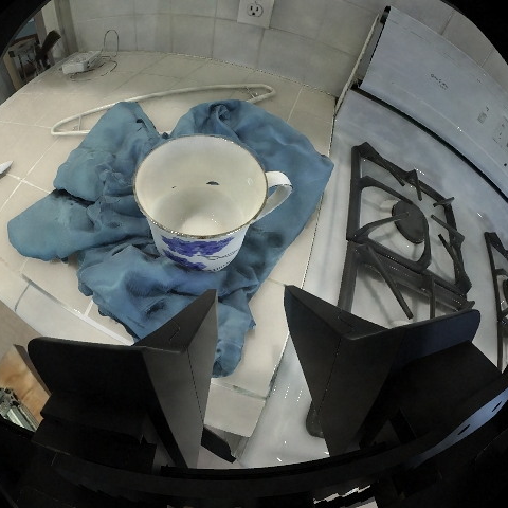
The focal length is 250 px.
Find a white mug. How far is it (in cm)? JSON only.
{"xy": [222, 216], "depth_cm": 25.1}
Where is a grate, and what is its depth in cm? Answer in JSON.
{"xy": [359, 238], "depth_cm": 28.5}
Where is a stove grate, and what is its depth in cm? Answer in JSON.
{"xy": [358, 255], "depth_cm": 27.6}
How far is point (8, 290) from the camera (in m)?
0.202
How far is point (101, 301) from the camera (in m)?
0.154
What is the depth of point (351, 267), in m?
0.267
